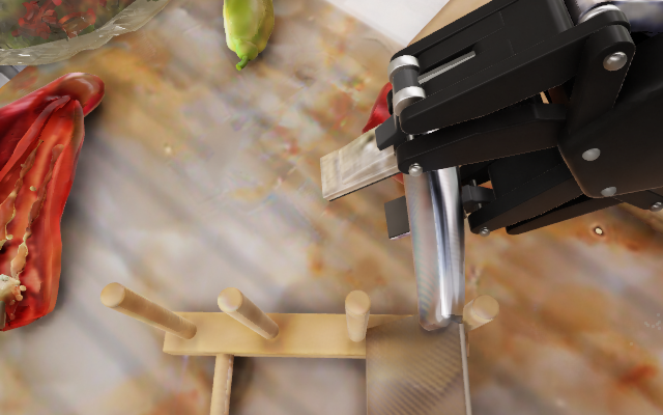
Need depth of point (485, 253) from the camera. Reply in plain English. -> Estimated at 28.5 cm.
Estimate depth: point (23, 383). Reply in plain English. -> I'd say 27.0 cm.
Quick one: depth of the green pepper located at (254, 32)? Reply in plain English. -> Approximately 33.0 cm.
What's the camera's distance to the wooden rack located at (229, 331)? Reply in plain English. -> About 25.9 cm from the camera.
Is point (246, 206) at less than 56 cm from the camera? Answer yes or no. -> yes
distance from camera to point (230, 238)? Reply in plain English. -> Depth: 29.6 cm.
